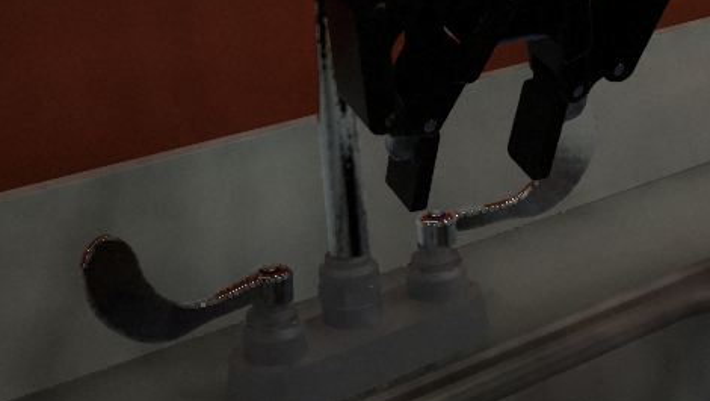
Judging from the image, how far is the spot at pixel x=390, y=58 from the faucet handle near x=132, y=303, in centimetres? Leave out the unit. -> 18.0
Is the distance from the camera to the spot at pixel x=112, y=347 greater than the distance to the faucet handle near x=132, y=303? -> Yes.
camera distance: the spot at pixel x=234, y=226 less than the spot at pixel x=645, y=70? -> Yes.
